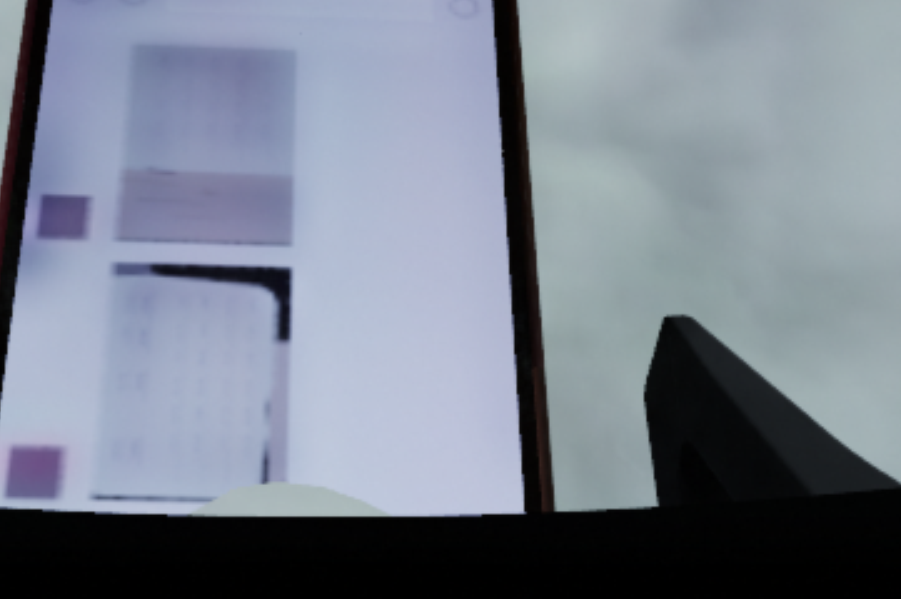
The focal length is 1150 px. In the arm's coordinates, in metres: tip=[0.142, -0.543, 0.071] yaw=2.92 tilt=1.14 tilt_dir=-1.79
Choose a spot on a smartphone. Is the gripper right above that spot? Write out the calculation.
Smartphone: pixel (235, 106)
Where the gripper would land: (291, 404)
Error right in the picture ~ -0.010 m
Error up in the picture ~ 0.047 m
Picture right, in the arm's axes = (cos(yaw), sin(yaw)) = (cos(2.92), sin(2.92)) = (-0.976, 0.220)
Picture up, in the arm's axes = (-sin(yaw), cos(yaw)) = (-0.220, -0.976)
Move = error right * picture right + error up * picture up = -0.010 * (-0.976, 0.220) + 0.047 * (-0.220, -0.976) = (-0.001, -0.048) m
Goal = tip + move = (0.142, -0.543) + (-0.001, -0.048) = (0.141, -0.591) m
Distance to move = sqrt((-0.001)**2 + (-0.048)**2) = 0.048 m
Lined up (within 0.02 m)? 0.048 >= 0.02, so no
